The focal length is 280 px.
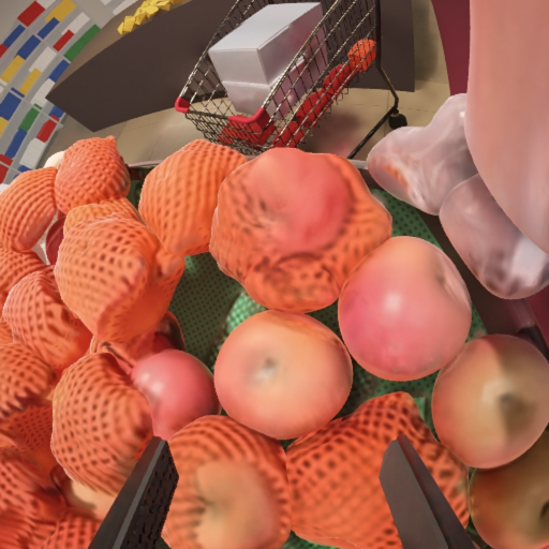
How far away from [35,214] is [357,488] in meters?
0.353

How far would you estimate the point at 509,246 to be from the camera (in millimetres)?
85

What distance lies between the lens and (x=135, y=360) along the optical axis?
0.573 ft

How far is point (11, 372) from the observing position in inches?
4.92

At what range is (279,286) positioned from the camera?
139 millimetres

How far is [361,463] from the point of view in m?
0.116

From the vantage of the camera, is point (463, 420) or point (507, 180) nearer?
point (507, 180)

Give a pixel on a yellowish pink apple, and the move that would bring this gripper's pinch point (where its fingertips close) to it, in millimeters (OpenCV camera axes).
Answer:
(496,420), offset (102, -4, 1)

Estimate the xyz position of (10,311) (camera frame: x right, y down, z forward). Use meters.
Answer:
(-0.215, 0.030, 0.152)

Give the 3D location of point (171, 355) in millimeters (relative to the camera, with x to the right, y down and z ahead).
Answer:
(-72, 56, 179)

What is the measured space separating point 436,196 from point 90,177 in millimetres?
294

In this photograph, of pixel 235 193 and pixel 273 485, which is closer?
pixel 273 485

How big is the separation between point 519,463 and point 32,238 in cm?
44.6

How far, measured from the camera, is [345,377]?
14.6 centimetres

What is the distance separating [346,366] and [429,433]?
70mm

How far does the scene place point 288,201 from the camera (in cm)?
15.6

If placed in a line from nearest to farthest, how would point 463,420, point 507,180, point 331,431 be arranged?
1. point 507,180
2. point 463,420
3. point 331,431

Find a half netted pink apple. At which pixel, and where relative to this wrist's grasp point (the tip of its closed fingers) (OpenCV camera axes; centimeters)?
[301, 219], offset (1.3, -10.2, 6.1)

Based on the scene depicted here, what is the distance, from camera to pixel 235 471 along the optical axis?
0.365 feet
